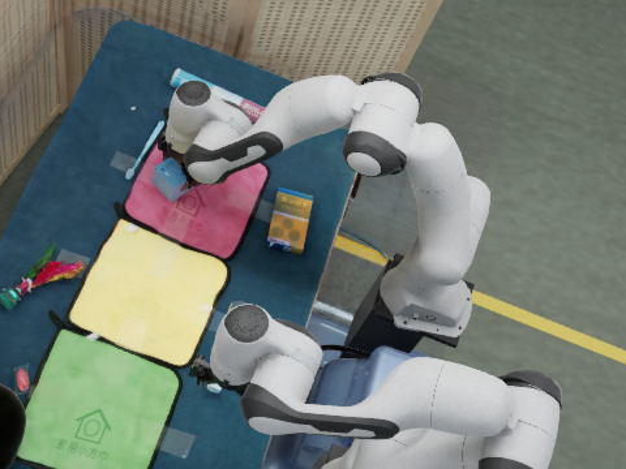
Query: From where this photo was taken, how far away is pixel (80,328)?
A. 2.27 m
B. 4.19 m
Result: A
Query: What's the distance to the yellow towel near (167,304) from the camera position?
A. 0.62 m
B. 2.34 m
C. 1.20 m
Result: B
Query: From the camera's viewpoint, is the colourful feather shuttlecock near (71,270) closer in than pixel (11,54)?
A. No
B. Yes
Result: B
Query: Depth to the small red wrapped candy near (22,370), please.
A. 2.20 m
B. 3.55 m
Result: A
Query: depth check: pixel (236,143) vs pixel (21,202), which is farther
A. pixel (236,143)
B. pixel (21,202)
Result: B
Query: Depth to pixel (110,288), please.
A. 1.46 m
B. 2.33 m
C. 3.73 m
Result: B
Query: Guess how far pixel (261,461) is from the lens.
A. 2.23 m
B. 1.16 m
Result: A
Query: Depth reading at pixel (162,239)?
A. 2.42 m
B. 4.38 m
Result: A
